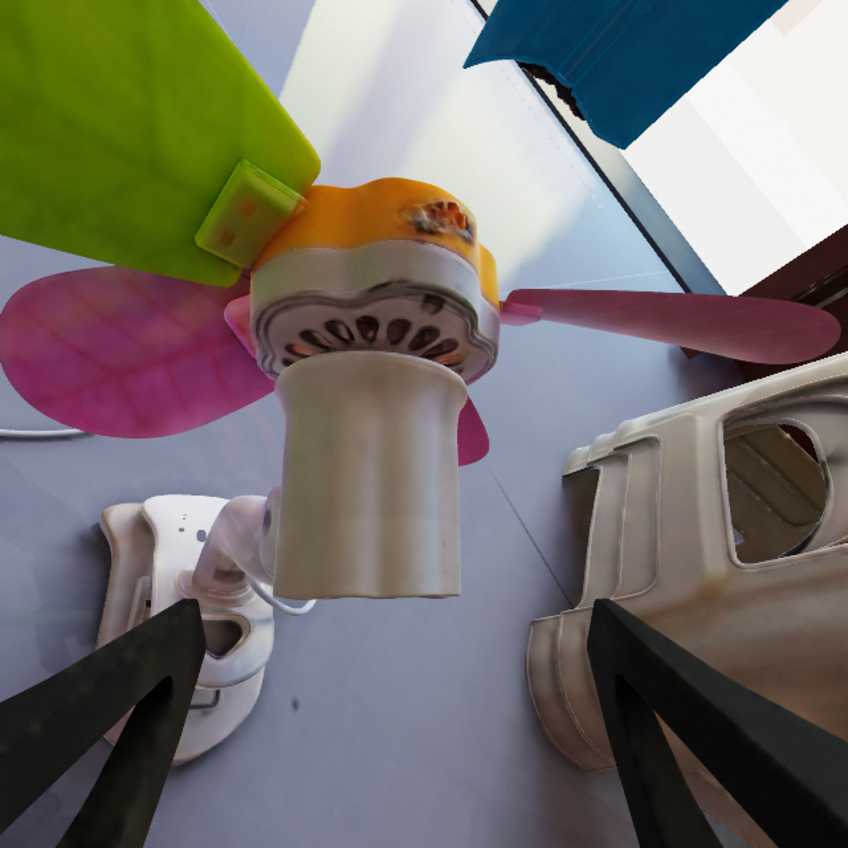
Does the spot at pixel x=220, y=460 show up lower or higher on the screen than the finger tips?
Higher.

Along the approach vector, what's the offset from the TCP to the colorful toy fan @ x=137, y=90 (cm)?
3.7 cm.

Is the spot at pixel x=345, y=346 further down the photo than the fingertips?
No.

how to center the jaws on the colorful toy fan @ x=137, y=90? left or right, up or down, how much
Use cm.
Left 5.2 cm / up 10.4 cm.

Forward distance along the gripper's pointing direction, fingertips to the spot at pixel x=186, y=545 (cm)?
14.4 cm.

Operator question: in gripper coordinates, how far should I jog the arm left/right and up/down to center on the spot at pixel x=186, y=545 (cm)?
Left 11.9 cm / down 8.3 cm.

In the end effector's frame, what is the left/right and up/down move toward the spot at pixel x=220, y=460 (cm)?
Left 13.2 cm / down 7.8 cm.

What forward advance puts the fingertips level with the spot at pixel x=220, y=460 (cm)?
23.5 cm.

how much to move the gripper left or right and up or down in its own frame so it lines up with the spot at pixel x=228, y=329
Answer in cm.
Left 6.2 cm / up 4.3 cm.

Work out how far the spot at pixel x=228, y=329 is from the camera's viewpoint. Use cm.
17.9 cm.

